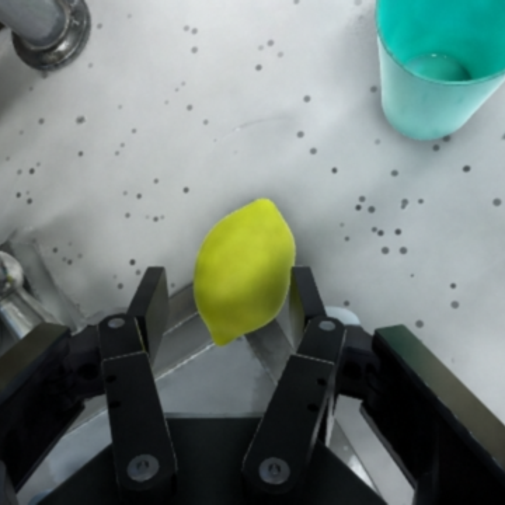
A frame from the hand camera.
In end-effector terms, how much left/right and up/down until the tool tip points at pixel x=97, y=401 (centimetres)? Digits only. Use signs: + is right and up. -7.7, -9.7
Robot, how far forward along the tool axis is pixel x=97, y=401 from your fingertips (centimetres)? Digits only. 4.0
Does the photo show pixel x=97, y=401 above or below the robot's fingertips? below
